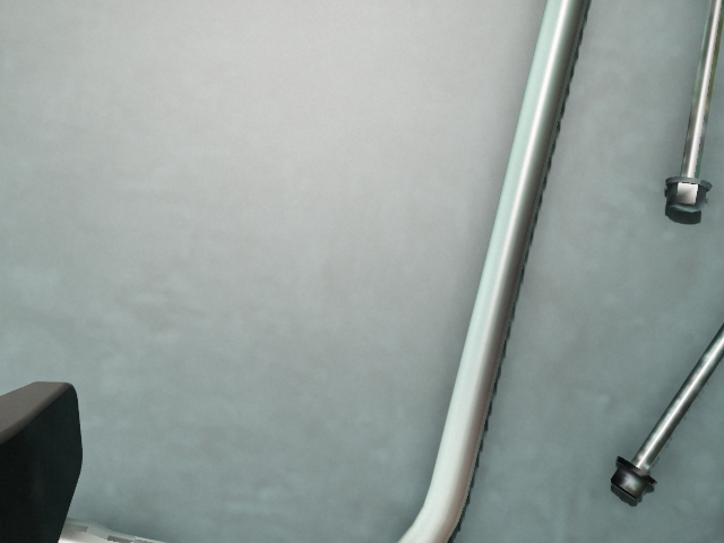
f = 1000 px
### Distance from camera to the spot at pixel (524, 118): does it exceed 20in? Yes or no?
no

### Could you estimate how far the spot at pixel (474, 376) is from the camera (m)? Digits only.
0.230

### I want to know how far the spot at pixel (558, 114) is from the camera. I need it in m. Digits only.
0.235

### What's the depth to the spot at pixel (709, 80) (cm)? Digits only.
23.5

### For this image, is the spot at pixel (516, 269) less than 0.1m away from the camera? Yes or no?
no

